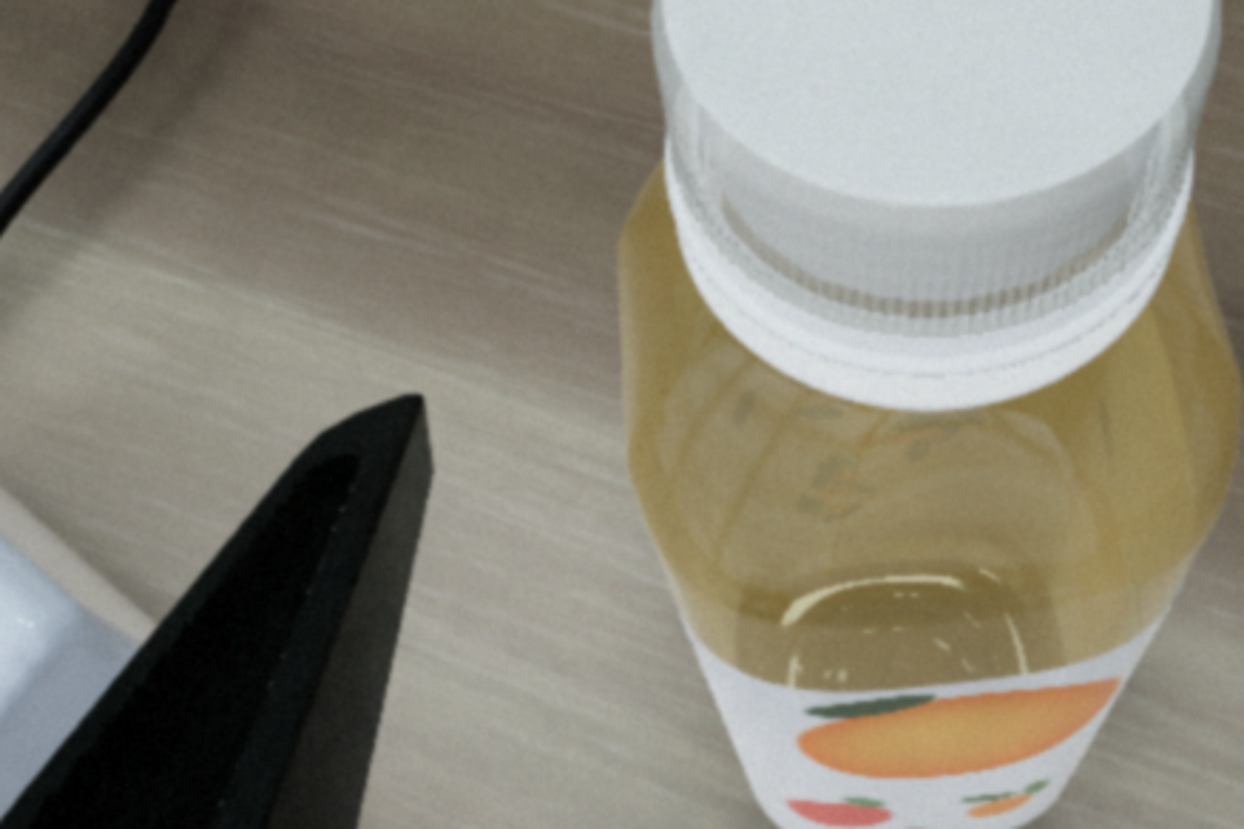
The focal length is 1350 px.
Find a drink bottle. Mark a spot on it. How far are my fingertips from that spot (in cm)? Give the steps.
Where the fingertips would meet: pixel (963, 399), depth: about 12.3 cm
Drink bottle: pixel (947, 486), depth: about 11.3 cm
Ahead = object depth - fingertip depth = 11.3 - 12.3 = -1.0 cm
Right of the fingertips: about -0.2 cm
Down from the fingertips: about 0.8 cm
Straight-line distance = sqrt(ahead^2 + right^2 + down^2) = sqrt((-1.0)^2 + (-0.2)^2 + 0.8^2) = 1.3 cm
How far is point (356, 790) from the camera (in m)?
0.104
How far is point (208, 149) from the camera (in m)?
0.318
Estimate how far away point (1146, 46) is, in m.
0.089
